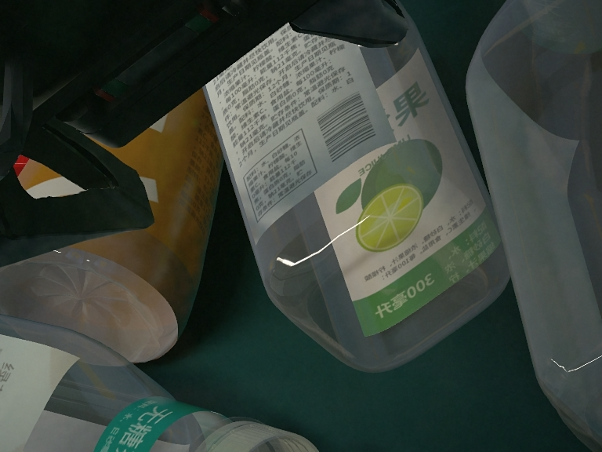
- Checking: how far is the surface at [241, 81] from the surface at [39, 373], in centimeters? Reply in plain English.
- I'd say 9.4 cm.
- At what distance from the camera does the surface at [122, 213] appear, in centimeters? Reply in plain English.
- Estimated at 57.8 cm.
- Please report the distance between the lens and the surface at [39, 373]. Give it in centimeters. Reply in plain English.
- The surface at [39, 373] sits about 61.2 cm away.
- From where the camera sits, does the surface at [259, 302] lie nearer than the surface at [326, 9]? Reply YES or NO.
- NO
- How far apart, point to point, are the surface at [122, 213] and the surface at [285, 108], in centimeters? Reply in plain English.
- The distance is about 5.8 cm.
